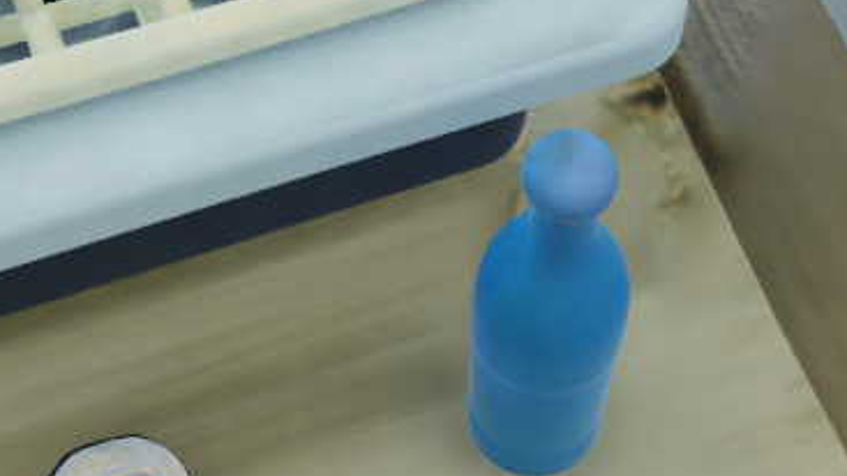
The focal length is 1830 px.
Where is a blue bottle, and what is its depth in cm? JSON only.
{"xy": [573, 333], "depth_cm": 34.8}
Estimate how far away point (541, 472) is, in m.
0.41
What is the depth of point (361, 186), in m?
0.42
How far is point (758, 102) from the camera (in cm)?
46.9
